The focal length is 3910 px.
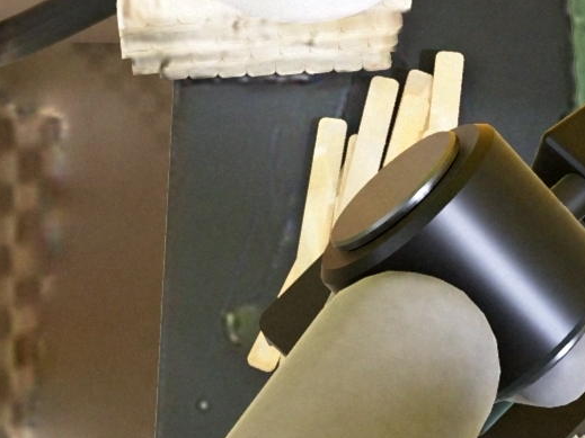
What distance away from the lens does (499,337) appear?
3.498 ft

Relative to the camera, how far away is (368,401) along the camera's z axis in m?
1.015

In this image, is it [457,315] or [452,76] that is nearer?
[457,315]

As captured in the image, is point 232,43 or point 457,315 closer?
point 457,315

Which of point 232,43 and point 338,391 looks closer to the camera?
point 338,391

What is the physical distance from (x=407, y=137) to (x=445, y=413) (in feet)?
1.617

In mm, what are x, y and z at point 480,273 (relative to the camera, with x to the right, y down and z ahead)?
(51, 15, 1062)

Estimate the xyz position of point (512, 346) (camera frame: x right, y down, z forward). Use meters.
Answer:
(0.060, 0.035, 1.067)

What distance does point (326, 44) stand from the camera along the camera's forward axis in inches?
60.28

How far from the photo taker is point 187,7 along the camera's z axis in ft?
4.976

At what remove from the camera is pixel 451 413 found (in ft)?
3.383

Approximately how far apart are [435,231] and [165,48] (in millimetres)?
477

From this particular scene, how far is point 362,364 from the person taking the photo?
40.34 inches

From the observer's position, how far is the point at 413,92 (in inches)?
60.13

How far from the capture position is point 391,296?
1.046m

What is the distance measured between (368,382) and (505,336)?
61mm

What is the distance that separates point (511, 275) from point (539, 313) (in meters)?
0.013
